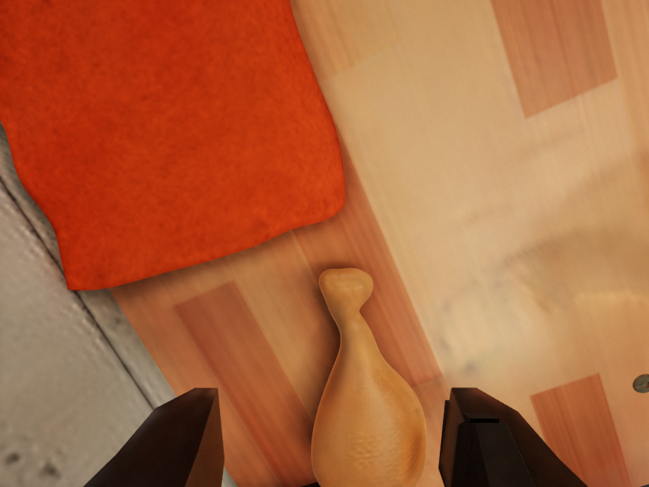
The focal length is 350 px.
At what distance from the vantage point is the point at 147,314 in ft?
0.471

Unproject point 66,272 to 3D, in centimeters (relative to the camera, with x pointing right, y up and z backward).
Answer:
(-9.2, -1.0, -12.4)

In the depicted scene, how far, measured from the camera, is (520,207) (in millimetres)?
127

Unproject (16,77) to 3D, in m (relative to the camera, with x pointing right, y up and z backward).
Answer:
(-0.101, 0.055, -0.115)

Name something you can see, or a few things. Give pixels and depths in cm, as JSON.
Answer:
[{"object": "drumstick", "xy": [387, 434], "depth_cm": 12.3}]

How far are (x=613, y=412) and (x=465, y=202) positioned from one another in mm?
115

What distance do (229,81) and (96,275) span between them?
0.271 feet

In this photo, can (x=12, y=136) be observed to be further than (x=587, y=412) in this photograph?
No

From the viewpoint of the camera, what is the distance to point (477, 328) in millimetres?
141

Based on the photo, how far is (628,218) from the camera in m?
0.127

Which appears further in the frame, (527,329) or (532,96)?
(527,329)

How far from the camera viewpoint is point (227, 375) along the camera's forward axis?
0.150 meters

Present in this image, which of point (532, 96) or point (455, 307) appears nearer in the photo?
point (532, 96)

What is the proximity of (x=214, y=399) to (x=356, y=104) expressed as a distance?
3.88 inches

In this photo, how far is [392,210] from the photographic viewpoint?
0.129m

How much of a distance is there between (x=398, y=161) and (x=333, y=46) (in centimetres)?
4.4

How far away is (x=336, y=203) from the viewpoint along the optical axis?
0.124 metres

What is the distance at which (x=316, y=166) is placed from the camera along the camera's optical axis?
119mm
